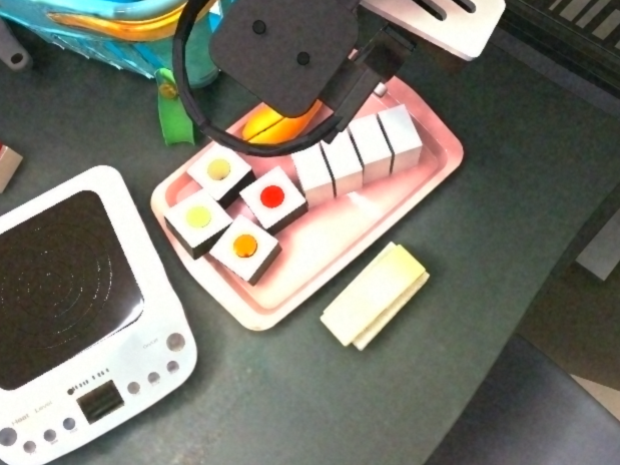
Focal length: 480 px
Measured from the camera, the spot at pixel (x=110, y=385) is 326 millimeters away.
The estimated distance from the toy omelette at (x=375, y=285) to the sushi slice at (x=208, y=221) is 130 millimeters.
The sushi slice at (x=208, y=221) has a depth from the camera of 355 millimeters.
Of the spot at pixel (x=612, y=267) and the toy omelette at (x=375, y=285), the shallower in depth is the toy omelette at (x=375, y=285).
Between the spot at pixel (x=110, y=385) and the spot at pixel (x=516, y=92), the distance is 379 millimeters.
The spot at pixel (x=327, y=332) lies at roughly 350 millimeters from the camera.
The spot at pixel (x=56, y=292) sits 344 millimeters from the camera.
